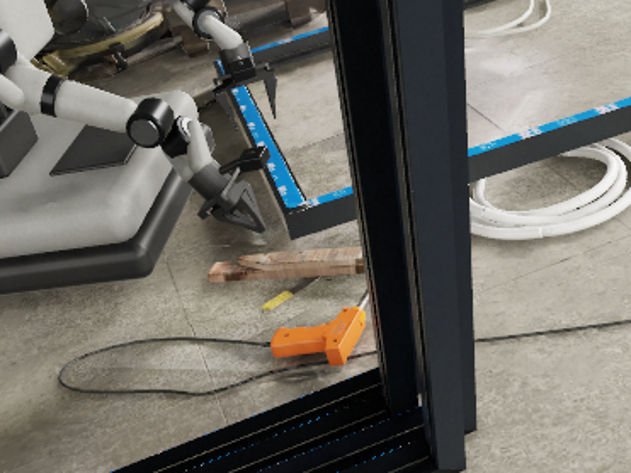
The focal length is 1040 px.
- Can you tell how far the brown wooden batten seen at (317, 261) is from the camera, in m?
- 1.66 metres.
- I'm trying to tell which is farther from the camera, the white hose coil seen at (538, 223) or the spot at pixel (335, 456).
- The white hose coil seen at (538, 223).
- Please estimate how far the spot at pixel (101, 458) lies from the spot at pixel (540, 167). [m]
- 0.90 metres.
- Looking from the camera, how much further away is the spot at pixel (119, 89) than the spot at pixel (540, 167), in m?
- 0.87 metres.
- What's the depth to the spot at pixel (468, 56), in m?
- 2.31 metres.
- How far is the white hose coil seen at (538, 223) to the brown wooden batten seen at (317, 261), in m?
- 0.35 metres.
